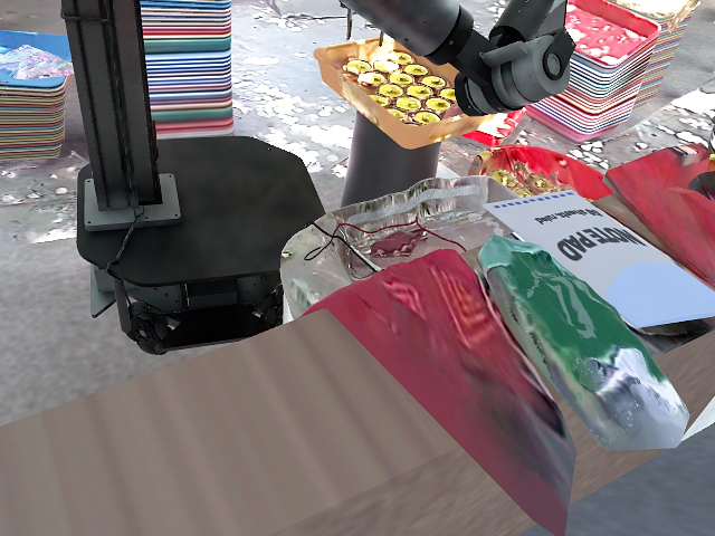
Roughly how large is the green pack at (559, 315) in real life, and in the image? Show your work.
Actual size: about 28.6 cm
Edge pixels: (496, 234), (663, 448)
Apparent size = sqrt((663 - 496)^2 + (448 - 234)^2) = 271 px
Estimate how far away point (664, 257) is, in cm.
78.7
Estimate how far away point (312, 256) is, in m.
1.057
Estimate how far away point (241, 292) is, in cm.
150.7
